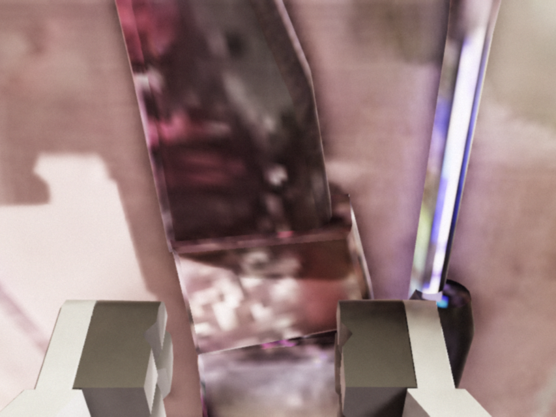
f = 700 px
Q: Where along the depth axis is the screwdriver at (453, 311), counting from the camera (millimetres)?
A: The camera is 127 millimetres from the screwdriver at (453, 311).
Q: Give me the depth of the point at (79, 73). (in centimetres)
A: Roughly 11.4 centimetres from the viewpoint.
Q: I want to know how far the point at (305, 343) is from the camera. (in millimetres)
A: The camera is 134 millimetres from the point at (305, 343).
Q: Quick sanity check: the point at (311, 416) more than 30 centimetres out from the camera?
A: no
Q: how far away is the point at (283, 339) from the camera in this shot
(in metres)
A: Close to 0.131 metres.
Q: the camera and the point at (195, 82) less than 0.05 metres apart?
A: no
